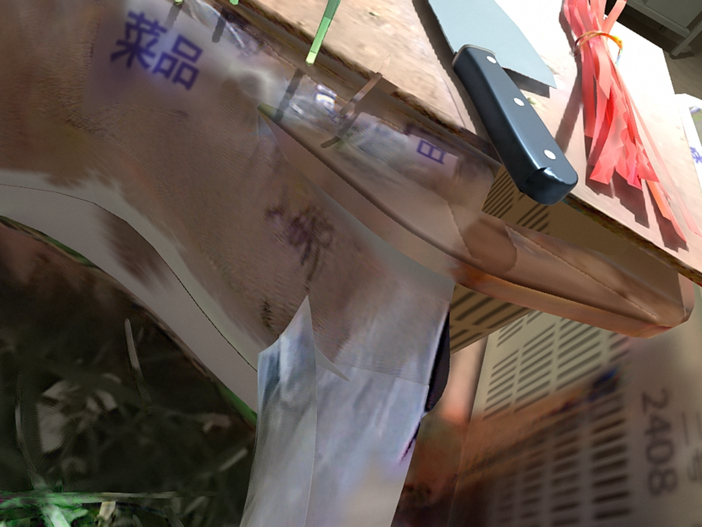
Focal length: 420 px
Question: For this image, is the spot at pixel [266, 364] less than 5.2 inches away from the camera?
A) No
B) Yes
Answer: A

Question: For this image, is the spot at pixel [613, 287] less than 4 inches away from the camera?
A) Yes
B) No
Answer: B

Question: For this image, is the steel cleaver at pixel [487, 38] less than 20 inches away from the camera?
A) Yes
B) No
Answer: A

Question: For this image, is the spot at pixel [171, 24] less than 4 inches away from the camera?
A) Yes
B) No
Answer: B

